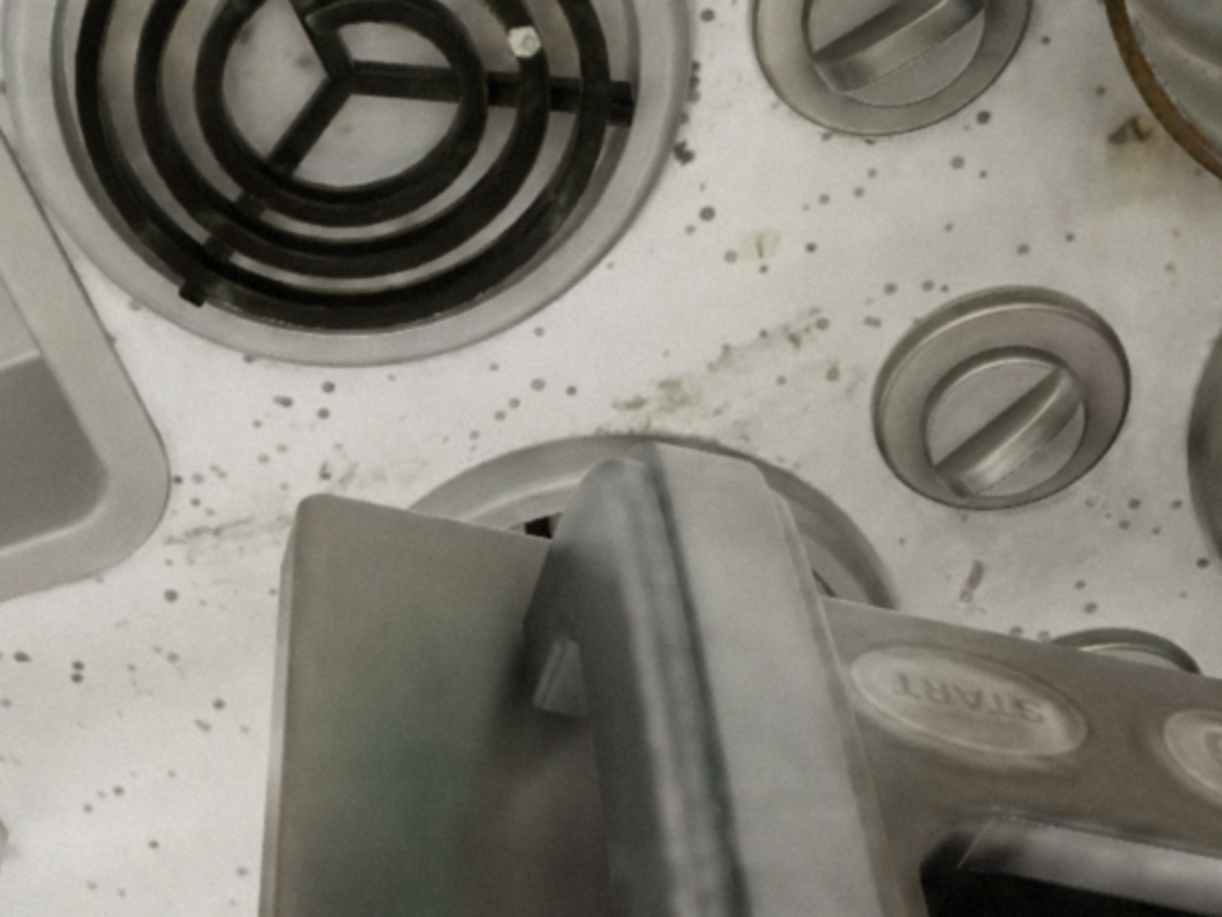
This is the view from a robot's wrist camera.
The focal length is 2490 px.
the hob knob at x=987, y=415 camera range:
21 inches.
